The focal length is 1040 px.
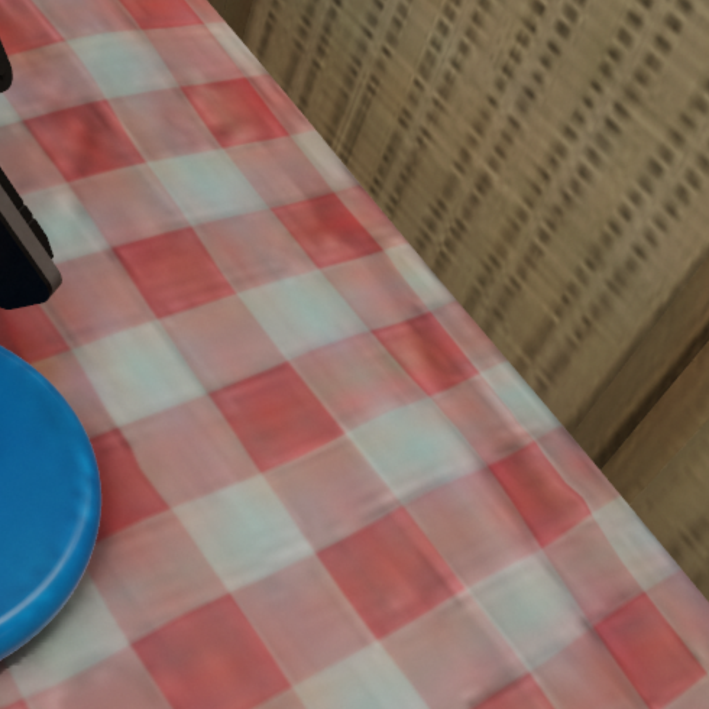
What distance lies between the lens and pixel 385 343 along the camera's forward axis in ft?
1.18

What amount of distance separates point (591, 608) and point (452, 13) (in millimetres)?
507

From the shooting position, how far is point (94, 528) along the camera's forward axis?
270 millimetres

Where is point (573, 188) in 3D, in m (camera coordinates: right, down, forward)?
(0.137, -0.101, 0.673)

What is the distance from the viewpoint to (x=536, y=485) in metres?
0.34

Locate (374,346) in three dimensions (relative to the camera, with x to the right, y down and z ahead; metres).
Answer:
(0.007, -0.002, 0.357)

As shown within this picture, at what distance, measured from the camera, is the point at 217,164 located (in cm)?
39.0

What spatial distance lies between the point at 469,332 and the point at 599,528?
0.09 metres

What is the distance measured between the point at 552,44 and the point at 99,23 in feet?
1.10

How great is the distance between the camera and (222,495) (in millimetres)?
305

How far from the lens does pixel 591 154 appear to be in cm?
65.5

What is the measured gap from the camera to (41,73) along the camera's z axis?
38.7 cm

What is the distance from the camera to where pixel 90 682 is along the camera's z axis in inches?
10.15

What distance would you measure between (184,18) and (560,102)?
302mm

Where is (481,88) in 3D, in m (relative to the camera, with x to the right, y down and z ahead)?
(0.083, -0.171, 0.719)

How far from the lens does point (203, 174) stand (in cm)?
38.4
